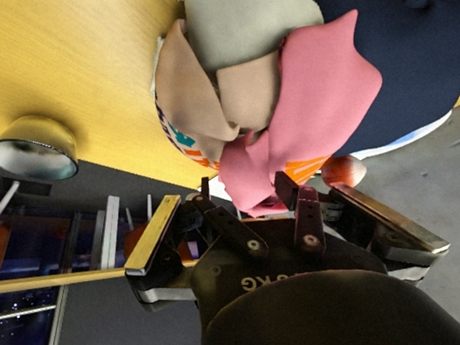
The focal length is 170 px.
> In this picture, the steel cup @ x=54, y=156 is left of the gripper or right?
The answer is left.
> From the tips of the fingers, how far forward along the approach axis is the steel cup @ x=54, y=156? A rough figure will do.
Looks like 0.10 meters.
